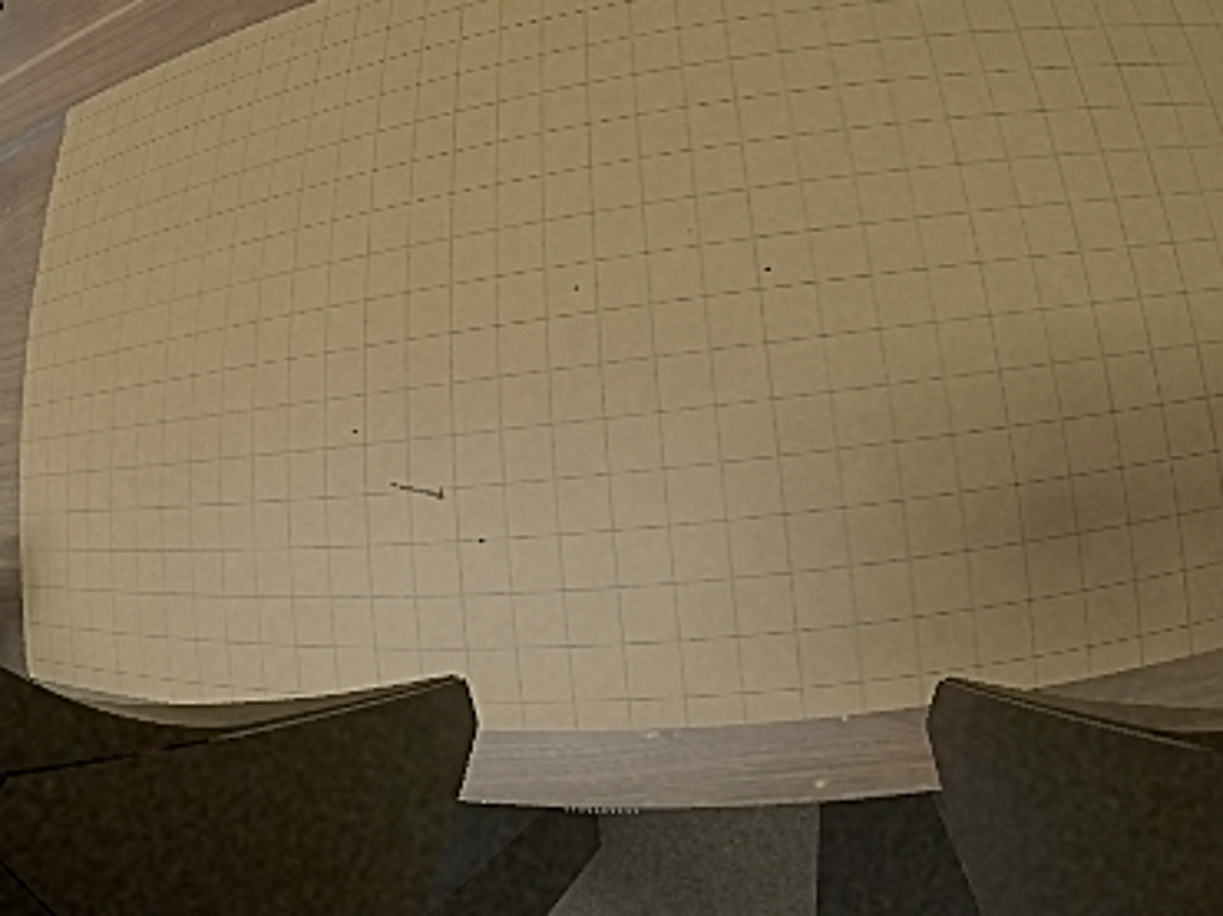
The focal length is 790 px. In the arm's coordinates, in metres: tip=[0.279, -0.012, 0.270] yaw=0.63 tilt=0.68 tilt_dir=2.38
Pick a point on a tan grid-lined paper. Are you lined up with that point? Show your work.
Tan grid-lined paper: at (1142, 428)
Where the gripper would land if lowered vertically: (778, 600)
Offset right in the picture ≈ 0.167 m
Offset up in the picture ≈ 0.069 m
Picture right, in the arm's axes = (cos(yaw), sin(yaw)) = (cos(0.63), sin(0.63)) = (0.808, 0.589)
Picture up, in the arm's axes = (-sin(yaw), cos(yaw)) = (-0.589, 0.808)
Move = offset right · picture right + offset up · picture up = 0.167 · (0.808, 0.589) + 0.069 · (-0.589, 0.808) = (0.094, 0.154) m
Goal = tip + move = (0.279, -0.012) + (0.094, 0.154) = (0.373, 0.142) m
Distance to move = √(0.094² + 0.154²) = 0.180 m
Lined up (within 0.02 m)? 0.180 ≥ 0.02, so no
